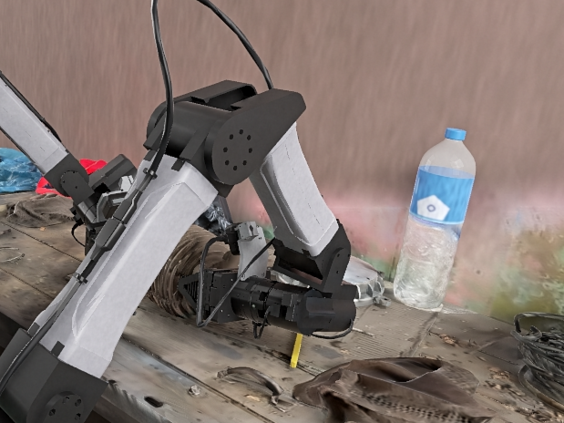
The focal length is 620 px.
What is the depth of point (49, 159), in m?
0.976
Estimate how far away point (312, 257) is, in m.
0.705
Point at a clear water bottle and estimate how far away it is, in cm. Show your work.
Pixel: (425, 229)
Endpoints: (416, 307), (453, 139)
Size in the image = √((453 - 416)² + (307 - 139)²) = 172 px
Actual size ≈ 28.5 cm
Depth = focal length · actual size / size in the image = 620 · 28.5 / 172 = 102.7 cm
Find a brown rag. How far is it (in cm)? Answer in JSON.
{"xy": [370, 391], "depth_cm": 75.8}
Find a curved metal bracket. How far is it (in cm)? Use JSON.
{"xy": [254, 374], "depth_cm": 76.9}
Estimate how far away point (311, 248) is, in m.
0.695
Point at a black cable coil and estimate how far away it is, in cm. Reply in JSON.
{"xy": [549, 369], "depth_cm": 88.7}
